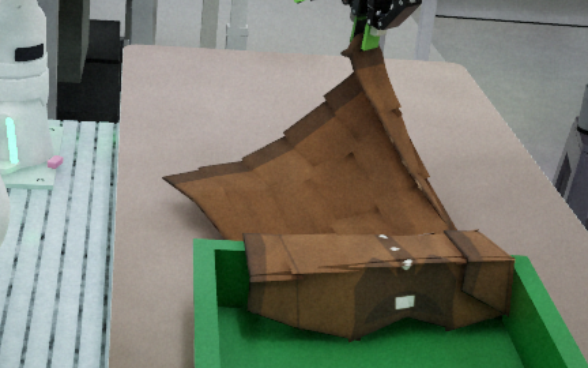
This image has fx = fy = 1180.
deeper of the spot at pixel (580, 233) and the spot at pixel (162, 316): The spot at pixel (580, 233)
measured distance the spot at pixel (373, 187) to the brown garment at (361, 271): 0.25 m
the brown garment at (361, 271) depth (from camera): 1.22 m
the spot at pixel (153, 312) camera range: 1.24 m
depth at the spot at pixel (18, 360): 1.38 m
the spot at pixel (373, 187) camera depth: 1.45 m
